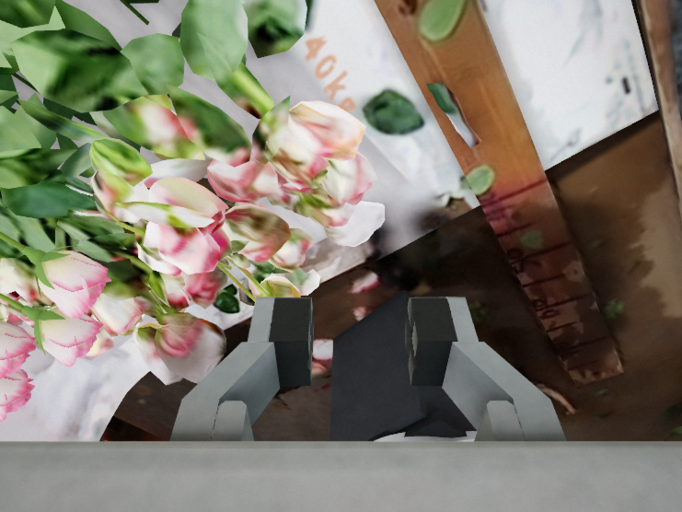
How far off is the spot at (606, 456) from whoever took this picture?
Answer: ~8.2 cm
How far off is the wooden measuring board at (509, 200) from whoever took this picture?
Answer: ~53.9 cm
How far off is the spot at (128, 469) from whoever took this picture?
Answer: ~8.0 cm
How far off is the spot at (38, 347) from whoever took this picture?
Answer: ~64.9 cm
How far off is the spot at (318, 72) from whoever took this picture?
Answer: ~46.1 cm
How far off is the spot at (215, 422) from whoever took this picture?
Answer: ~9.5 cm
